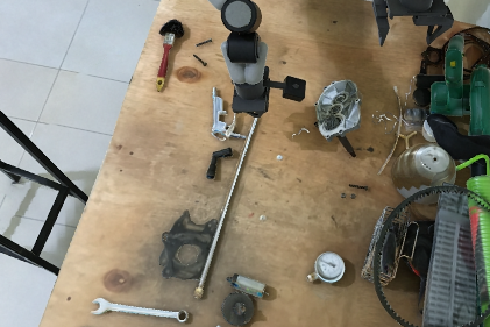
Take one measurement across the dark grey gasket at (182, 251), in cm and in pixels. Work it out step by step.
Actual size ≈ 11.5 cm
Edges: (175, 276), (192, 221)
Size in pixels = √((192 - 175)² + (276 - 221)²) = 58 px
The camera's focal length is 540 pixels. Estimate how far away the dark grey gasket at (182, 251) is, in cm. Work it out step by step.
Distance = focal length × actual size / size in pixels = 540 × 11.5 / 58 = 107.1 cm
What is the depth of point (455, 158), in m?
1.14
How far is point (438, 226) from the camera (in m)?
1.07
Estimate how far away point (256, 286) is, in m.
1.06
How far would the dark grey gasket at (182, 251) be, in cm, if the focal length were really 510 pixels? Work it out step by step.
Distance = focal length × actual size / size in pixels = 510 × 11.5 / 58 = 101.1 cm
